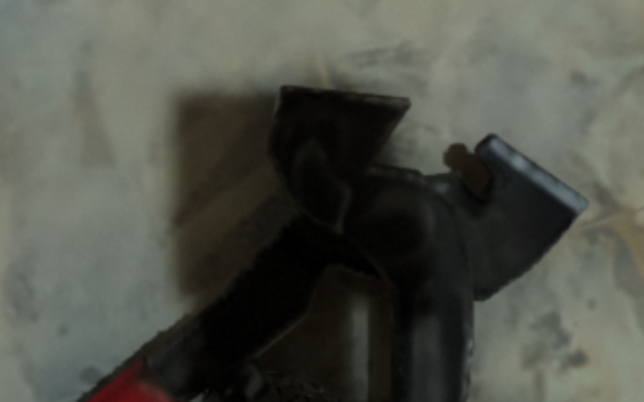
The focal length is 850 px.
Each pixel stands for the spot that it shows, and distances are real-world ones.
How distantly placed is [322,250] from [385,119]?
0.089 feet

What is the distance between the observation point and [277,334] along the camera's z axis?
161mm

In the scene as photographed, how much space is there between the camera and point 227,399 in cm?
16.3

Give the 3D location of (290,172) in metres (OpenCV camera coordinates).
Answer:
(-0.006, -0.005, 0.160)

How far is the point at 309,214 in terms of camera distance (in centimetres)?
15.8

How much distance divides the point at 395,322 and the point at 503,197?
0.101 feet

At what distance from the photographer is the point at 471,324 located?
153 millimetres

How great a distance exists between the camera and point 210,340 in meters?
0.159

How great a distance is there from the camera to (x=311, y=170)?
0.159 meters

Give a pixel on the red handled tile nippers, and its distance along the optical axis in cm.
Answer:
(481, 246), 15.8 cm

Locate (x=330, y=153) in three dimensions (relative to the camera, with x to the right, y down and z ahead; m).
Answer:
(0.002, -0.009, 0.159)

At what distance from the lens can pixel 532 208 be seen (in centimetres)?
15.7

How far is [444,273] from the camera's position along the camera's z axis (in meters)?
0.154

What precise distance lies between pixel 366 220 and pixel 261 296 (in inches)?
0.94
